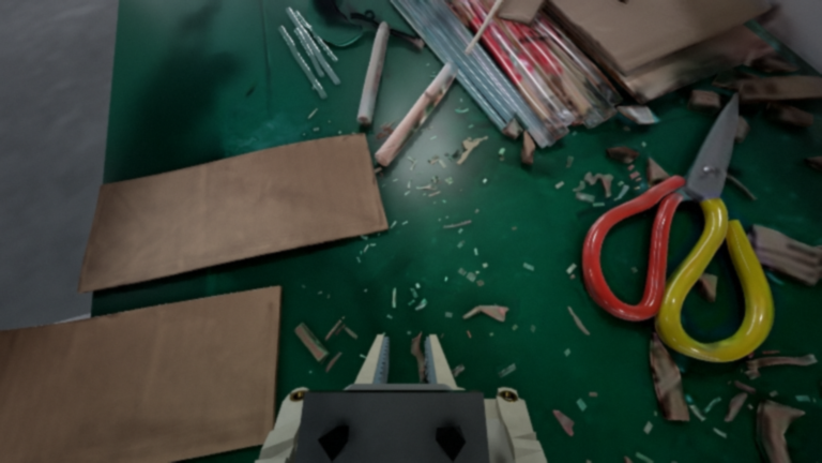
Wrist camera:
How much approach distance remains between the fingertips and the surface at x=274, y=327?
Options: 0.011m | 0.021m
0.021m
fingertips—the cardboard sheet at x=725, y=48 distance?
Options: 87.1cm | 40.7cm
40.7cm
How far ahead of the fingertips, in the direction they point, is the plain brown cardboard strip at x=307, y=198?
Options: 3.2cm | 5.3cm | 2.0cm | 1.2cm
5.3cm
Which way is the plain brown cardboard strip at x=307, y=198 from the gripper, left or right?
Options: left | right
left
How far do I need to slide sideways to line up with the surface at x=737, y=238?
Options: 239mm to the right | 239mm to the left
239mm to the right
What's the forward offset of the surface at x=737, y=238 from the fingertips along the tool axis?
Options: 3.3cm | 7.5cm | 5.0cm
3.3cm
